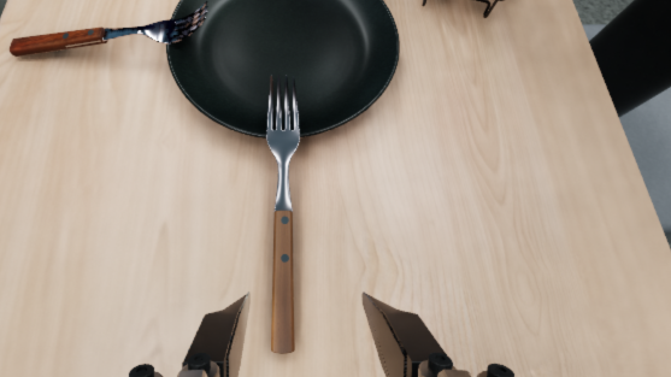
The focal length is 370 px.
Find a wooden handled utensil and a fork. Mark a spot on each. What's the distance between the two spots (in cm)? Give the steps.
Wooden handled utensil: at (284, 290), depth ≈ 25.9 cm
Fork: at (36, 46), depth ≈ 34.2 cm
Gap across the image ≈ 30.8 cm
Depth gap = 34.2 - 25.9 = 8.3 cm
Distance = √(gap across the image² + depth gap²) = √(30.8² + 8.3²) = 31.9 cm
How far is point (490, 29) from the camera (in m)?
0.372
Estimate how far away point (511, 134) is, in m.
0.327
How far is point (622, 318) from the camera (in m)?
0.269
